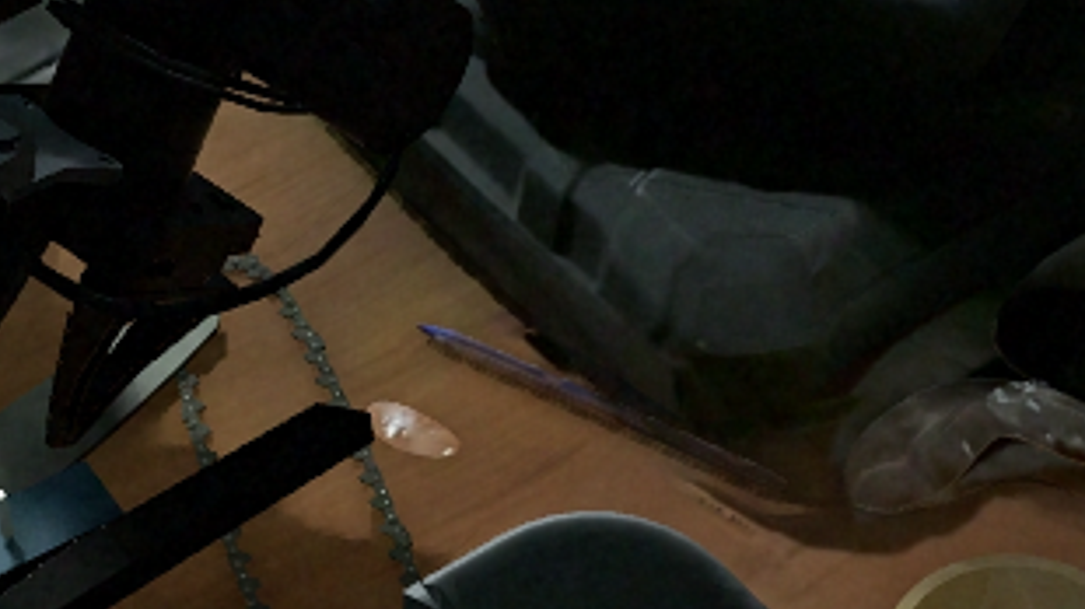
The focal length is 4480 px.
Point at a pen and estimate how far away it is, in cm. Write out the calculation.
Position in the image: (631, 418)
Opposite edges: (417, 324), (787, 488)
Size in pixels = √((787 − 417)² + (488 − 324)²) = 405 px
Actual size ≈ 15.2 cm
Depth = focal length × actual size / size in pixels = 4480 × 15.2 / 405 = 168.1 cm
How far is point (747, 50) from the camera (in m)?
1.614
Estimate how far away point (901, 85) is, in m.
1.610
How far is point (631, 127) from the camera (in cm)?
162.3
